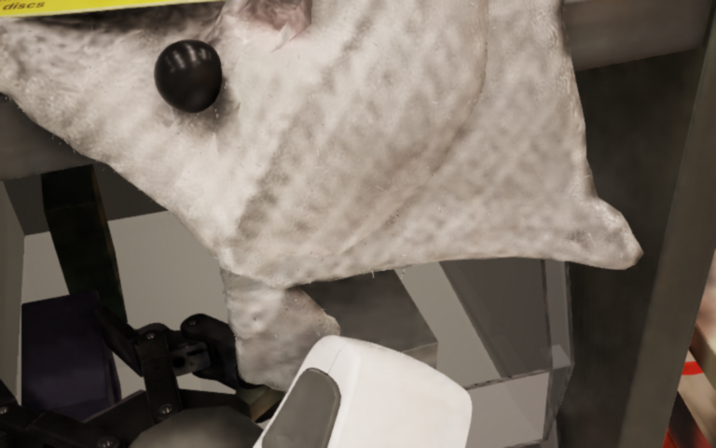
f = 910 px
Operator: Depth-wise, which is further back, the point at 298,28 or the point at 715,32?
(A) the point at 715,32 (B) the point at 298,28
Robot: A
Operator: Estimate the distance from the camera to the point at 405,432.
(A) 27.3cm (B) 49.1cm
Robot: A
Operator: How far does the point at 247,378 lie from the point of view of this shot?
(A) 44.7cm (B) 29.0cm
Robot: B
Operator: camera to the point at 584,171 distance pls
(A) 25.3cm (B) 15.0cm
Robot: A
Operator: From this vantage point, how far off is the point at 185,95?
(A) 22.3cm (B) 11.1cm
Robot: A
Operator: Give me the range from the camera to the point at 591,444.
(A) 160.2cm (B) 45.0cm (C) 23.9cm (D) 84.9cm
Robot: B
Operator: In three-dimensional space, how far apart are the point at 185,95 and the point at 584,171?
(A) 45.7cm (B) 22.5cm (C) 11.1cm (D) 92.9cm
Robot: C
